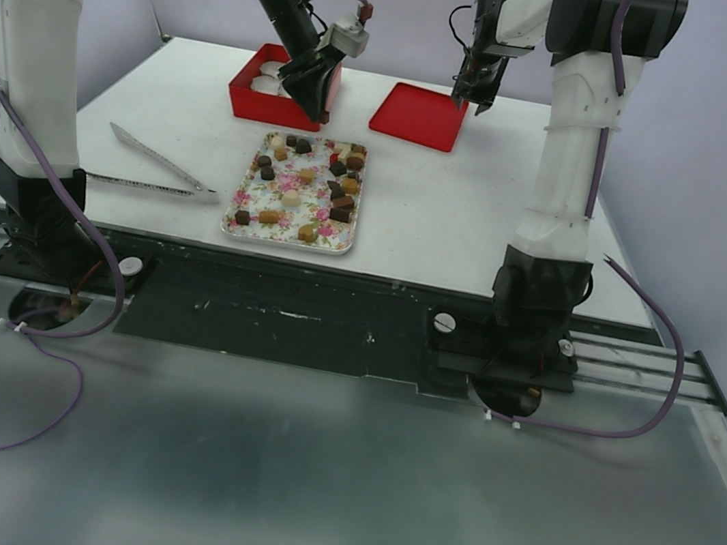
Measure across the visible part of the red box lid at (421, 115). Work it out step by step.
Actual size ≈ 20.5 cm
Edge pixels: (381, 103), (460, 127)
Size in pixels = sqrt((460 - 381)^2 + (127 - 103)^2) = 83 px
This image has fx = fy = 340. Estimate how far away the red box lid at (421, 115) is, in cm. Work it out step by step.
Distance = focal length * actual size / size in pixels = 340 * 20.5 / 83 = 84.0 cm
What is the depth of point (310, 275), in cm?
53.8
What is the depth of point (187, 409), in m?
0.390
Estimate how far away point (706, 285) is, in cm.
52.3
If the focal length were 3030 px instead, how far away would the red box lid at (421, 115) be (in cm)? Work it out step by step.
Distance = focal length * actual size / size in pixels = 3030 * 20.5 / 83 = 748.4 cm
